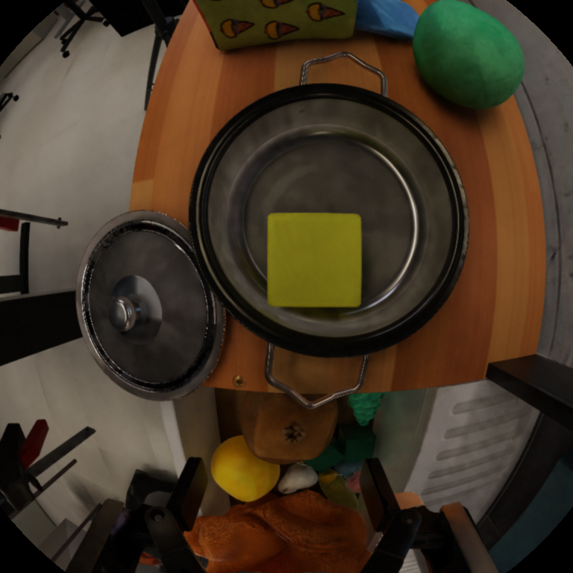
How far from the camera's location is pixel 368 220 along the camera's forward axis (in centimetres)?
10.2

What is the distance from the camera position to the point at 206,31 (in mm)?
98

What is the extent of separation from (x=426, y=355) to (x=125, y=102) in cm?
121.9

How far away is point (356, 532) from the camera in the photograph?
0.132m

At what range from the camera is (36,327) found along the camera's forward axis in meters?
0.226

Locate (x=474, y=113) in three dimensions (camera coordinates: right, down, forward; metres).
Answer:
(0.112, -0.103, 0.092)

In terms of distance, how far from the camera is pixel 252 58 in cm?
9.9

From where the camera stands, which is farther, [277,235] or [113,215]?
[113,215]

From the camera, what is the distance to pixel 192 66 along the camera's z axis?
10.1 centimetres

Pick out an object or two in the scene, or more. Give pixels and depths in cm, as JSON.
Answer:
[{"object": "steel pot lid", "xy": [153, 261], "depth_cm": 10.7}, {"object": "green ball", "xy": [477, 79], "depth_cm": 5.8}, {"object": "yellow block", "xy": [325, 257], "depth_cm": 7.3}, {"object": "small steel pan", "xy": [297, 127], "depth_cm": 9.5}]

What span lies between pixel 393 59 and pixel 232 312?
0.164m

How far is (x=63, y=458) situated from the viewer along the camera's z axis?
0.863 meters

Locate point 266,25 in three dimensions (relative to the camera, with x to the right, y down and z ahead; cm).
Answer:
(-1.0, -13.8, 8.0)

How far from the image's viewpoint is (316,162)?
0.101 meters

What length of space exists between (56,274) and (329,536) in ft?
4.022

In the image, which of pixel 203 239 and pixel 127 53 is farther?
pixel 127 53

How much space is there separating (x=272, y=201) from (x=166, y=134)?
7.3 cm

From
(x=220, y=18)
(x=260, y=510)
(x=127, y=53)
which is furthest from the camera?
(x=127, y=53)
